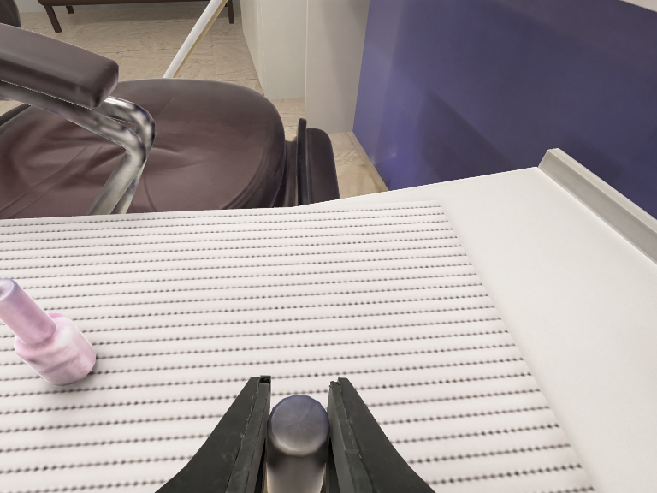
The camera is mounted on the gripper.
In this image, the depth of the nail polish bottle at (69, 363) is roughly 18.3 cm.
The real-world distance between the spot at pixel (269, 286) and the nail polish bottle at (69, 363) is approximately 12.1 cm.
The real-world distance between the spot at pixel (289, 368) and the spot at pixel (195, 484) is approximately 16.2 cm.
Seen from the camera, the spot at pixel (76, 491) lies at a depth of 16.2 cm.
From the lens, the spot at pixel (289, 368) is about 21.1 cm away.
